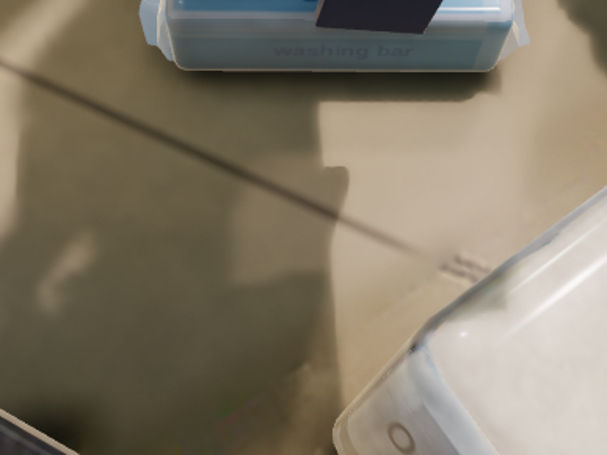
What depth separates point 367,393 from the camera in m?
0.166

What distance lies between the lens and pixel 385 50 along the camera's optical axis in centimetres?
24.1

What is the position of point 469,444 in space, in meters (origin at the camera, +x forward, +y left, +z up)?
(0.125, -0.024, -0.032)

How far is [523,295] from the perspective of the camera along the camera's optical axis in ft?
0.420

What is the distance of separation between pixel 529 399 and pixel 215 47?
0.493ft

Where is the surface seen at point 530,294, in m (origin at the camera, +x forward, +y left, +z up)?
(0.128, -0.034, -0.010)

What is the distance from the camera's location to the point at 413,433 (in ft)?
0.474

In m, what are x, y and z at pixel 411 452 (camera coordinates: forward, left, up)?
(0.151, -0.019, -0.040)

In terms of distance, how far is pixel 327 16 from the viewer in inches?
7.63

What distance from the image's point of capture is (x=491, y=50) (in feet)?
0.792

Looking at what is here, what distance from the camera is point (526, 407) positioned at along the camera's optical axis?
122mm

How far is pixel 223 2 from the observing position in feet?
0.751

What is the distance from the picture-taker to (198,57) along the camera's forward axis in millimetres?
243

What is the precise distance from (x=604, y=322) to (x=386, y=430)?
49mm

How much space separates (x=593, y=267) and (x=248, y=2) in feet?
0.439
